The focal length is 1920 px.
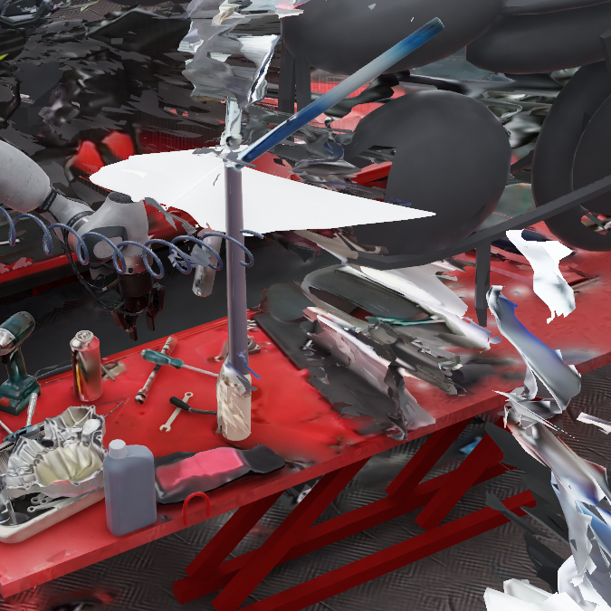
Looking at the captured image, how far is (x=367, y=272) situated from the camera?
460.0 centimetres

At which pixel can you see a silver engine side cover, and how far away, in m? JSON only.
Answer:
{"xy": [76, 471], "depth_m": 4.059}

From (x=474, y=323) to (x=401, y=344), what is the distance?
35.1cm

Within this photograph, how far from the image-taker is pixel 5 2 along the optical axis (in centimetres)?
455.9

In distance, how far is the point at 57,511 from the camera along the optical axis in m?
3.97

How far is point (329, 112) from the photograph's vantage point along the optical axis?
13.968 feet

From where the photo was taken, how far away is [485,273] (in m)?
4.49

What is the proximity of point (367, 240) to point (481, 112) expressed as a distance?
0.39m

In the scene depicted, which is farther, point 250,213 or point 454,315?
point 454,315

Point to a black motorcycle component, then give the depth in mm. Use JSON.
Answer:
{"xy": [191, 473], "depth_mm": 4072}

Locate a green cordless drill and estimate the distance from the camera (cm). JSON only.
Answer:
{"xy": [16, 402], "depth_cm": 429.0}

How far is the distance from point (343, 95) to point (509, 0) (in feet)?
1.67

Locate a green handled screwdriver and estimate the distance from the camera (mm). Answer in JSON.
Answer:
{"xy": [176, 364], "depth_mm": 4414}

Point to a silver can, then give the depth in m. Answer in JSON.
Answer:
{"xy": [88, 383], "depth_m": 4.317}

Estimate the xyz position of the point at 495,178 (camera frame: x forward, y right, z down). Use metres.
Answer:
(4.358, 0.431, -0.287)

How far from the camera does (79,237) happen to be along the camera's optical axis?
392.5cm

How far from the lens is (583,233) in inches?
186.14

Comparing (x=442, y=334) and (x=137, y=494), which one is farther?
(x=442, y=334)

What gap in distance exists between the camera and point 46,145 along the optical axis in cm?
541.9

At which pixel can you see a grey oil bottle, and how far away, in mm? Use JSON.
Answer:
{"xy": [129, 509], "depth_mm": 3940}

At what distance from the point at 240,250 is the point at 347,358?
474mm

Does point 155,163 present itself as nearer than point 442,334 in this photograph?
Yes

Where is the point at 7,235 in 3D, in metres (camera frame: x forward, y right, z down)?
(5.541, -0.860, -0.201)
